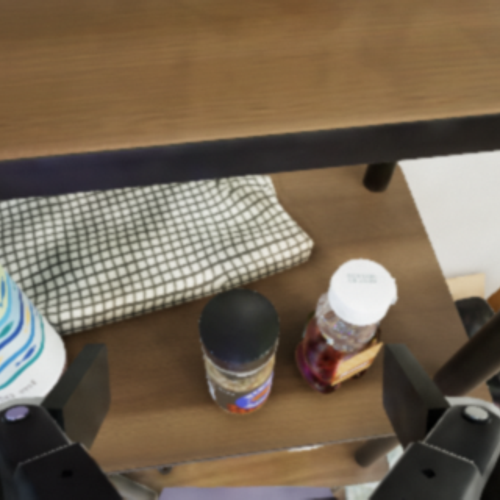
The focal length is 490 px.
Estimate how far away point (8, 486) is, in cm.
8.9
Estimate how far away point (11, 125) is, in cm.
9.9
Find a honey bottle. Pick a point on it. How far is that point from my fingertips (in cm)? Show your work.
Where the fingertips would meet: pixel (245, 355), depth ≈ 16.2 cm
Honey bottle: pixel (355, 346), depth ≈ 35.3 cm
Forward = object depth - fingertip depth = 35.3 - 16.2 = 19.1 cm
Right of the fingertips ≈ 7.9 cm
Down from the fingertips ≈ 3.4 cm
Distance = √(forward² + right² + down²) = √(19.1² + 7.9² + 3.4²) = 20.9 cm
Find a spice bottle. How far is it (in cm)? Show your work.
Position in the image: (241, 400)
Opposite edges: (209, 384), (271, 383)
Span in pixels = √((271 - 209)² + (384 - 383)²) = 62 px
Physical span ≈ 4.7 cm
Distance = focal length · physical span / span in pixels = 490 · 4.7 / 62 = 37.1 cm
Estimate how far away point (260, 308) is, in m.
0.317
